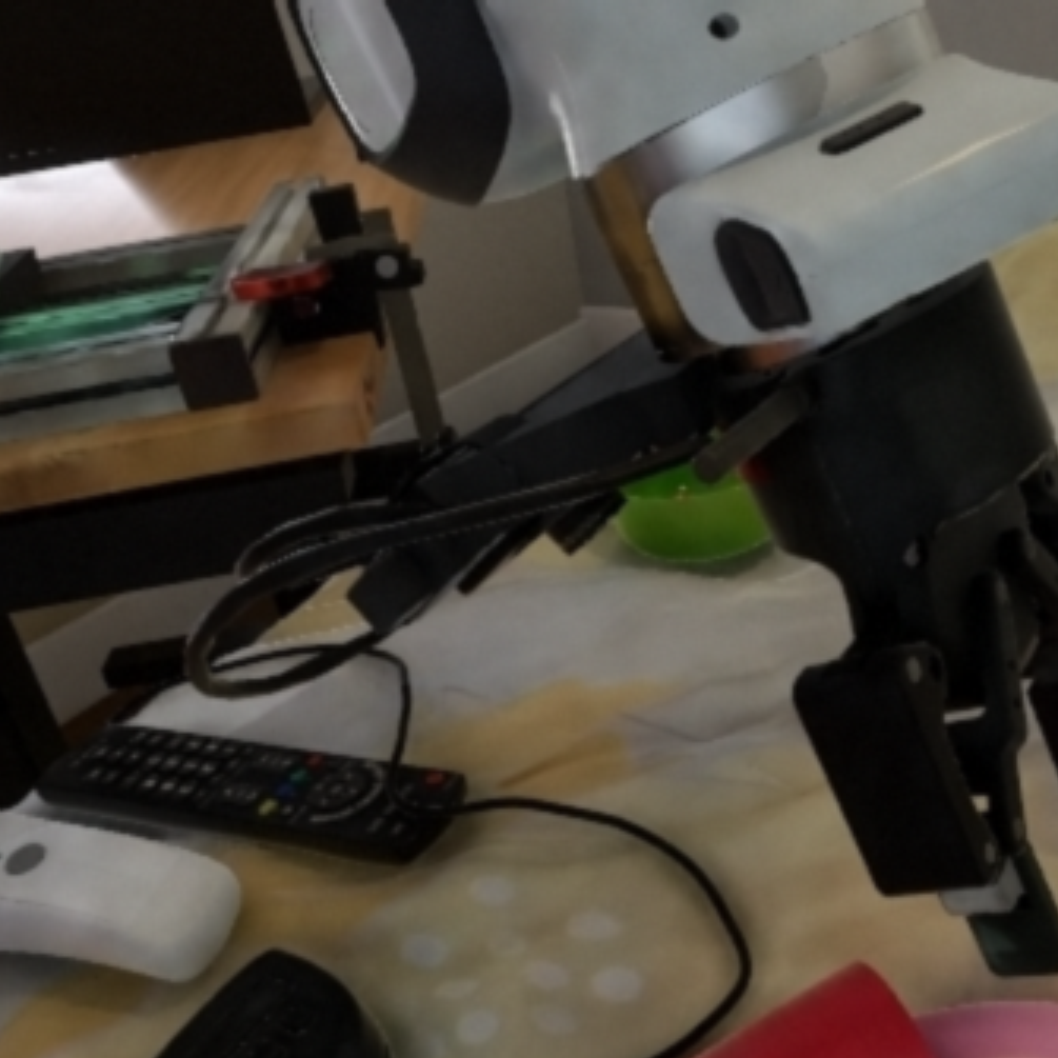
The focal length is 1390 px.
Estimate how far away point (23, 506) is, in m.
0.76
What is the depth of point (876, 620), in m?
0.33
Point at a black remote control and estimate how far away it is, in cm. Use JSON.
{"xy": [247, 806], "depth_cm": 57.8}
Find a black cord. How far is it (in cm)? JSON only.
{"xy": [405, 686], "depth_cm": 63.2}
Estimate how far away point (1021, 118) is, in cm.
25.0
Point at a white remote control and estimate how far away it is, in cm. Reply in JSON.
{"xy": [52, 876], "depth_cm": 51.2}
